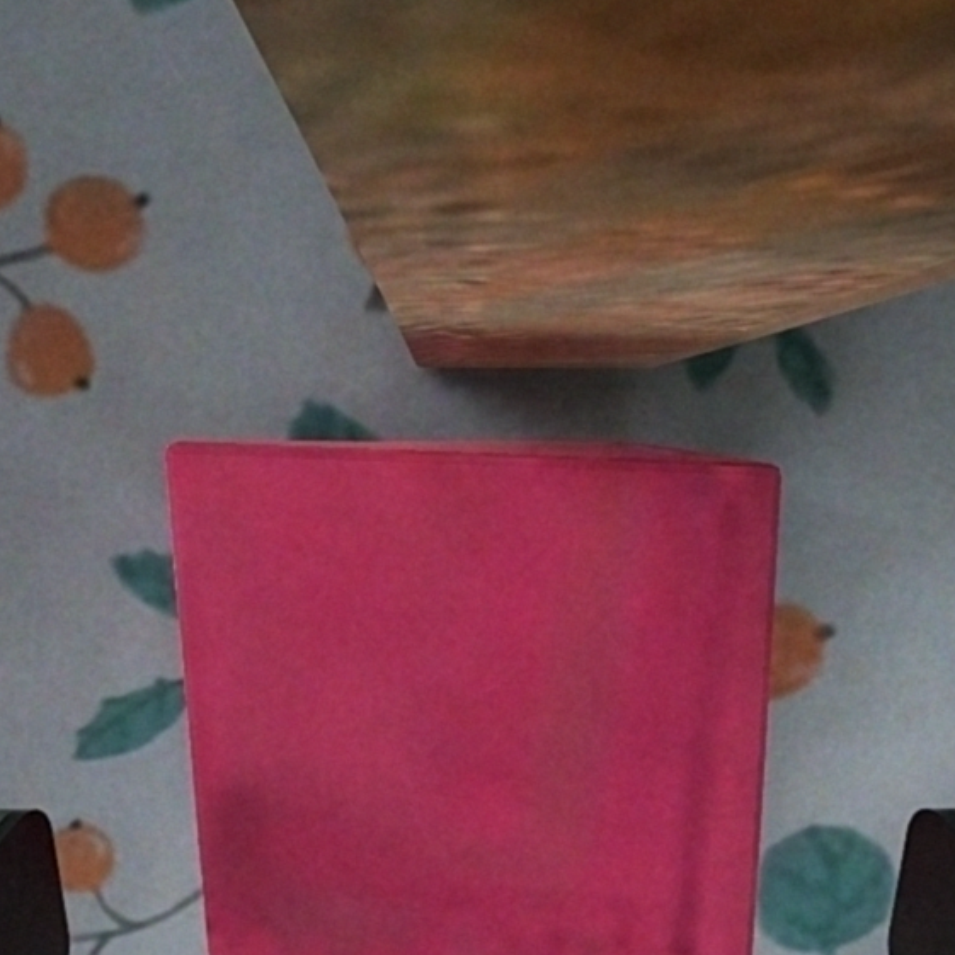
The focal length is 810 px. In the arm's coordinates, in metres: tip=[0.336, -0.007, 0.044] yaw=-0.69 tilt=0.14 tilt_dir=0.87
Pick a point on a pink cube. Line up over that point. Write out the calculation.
Pink cube: at (598, 691)
Spot straight below the gripper: (474, 783)
Gap right in the image ≈ 0.015 m
Gap up in the image ≈ 0.011 m
Image right, in the arm's axes = (cos(yaw), sin(yaw)) = (cos(-0.69), sin(-0.69)) = (0.771, -0.637)
Image up, in the arm's axes = (-sin(yaw), cos(yaw)) = (0.637, 0.771)
Move = gap right × image right + gap up × image up = 0.015 × (0.771, -0.637) + 0.011 × (0.637, 0.771) = (0.019, -0.001) m
Goal = tip + move = (0.336, -0.007) + (0.019, -0.001) = (0.355, -0.008) m
Length of the move = √(0.019² + (-0.001)²) = 0.019 m
Lined up already (within 0.02 m)? 0.019 < 0.02, so yes
